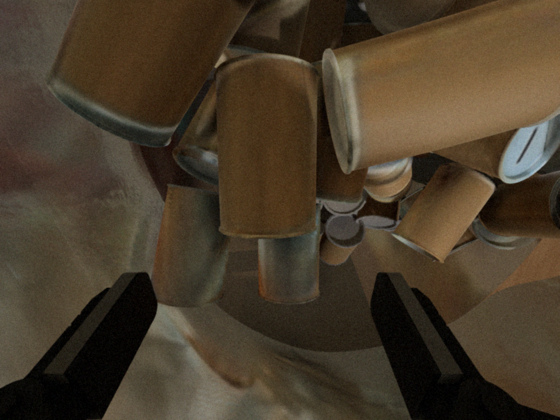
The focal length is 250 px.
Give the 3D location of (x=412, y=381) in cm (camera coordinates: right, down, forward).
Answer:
(3.6, 4.7, 6.8)

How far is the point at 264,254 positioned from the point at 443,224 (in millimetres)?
192

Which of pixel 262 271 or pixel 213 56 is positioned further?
pixel 262 271

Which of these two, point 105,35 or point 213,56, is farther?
point 213,56

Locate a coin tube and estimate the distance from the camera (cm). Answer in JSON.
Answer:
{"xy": [257, 88], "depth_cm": 13.1}

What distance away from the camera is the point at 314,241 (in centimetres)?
24.3

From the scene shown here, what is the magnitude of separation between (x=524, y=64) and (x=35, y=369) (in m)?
0.192

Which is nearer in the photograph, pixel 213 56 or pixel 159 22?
pixel 159 22

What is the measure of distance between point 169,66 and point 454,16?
0.131 m

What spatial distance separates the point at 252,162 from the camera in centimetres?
13.6

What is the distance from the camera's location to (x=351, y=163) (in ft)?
0.403

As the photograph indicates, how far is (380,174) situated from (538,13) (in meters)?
0.187

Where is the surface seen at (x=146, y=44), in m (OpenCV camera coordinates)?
(-0.059, -0.073, 0.110)

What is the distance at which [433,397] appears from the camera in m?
0.061

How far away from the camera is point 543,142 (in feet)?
0.716

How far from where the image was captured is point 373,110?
10.7cm

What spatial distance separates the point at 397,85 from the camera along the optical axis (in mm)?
104

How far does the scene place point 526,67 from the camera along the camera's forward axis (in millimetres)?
101
